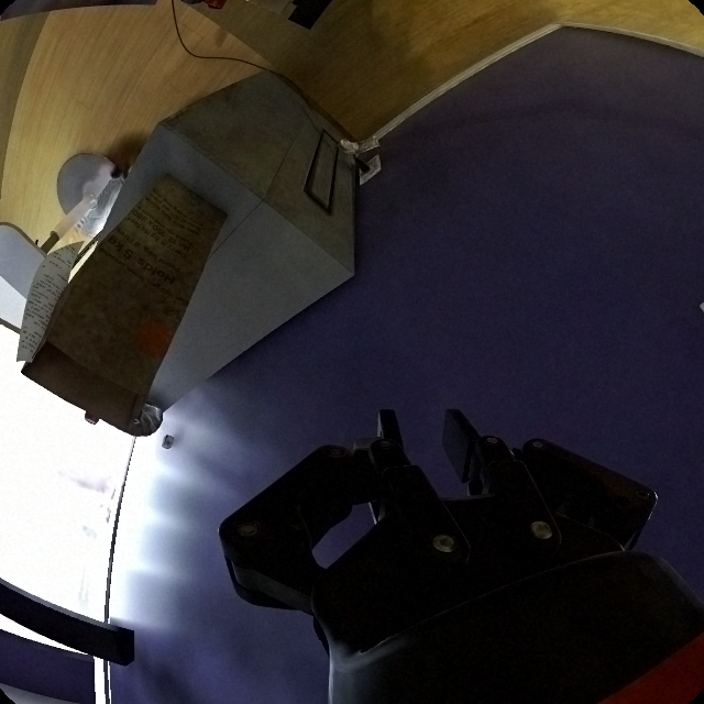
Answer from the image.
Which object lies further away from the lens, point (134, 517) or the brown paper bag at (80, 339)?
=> point (134, 517)
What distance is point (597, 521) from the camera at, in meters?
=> 0.077 metres
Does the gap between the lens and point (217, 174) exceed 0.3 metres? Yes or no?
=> yes
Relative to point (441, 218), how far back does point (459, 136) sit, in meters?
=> 0.099 metres
